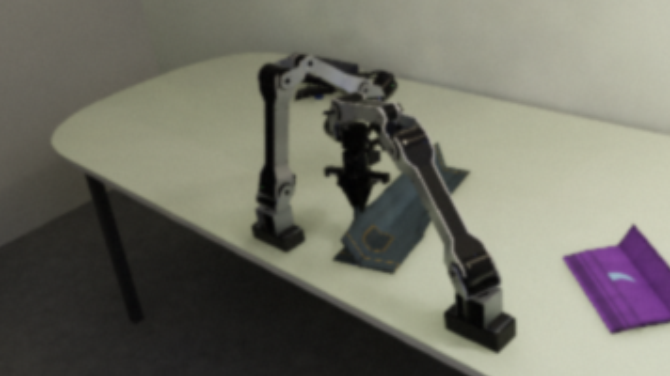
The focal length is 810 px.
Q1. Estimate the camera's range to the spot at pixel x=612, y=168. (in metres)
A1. about 2.05 m

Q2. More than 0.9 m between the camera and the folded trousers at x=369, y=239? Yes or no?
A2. yes

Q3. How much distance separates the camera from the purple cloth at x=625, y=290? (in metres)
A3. about 1.60 m

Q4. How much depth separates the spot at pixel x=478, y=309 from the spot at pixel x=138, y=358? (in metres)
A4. about 1.31 m

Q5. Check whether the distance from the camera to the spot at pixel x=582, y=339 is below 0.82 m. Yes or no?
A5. no

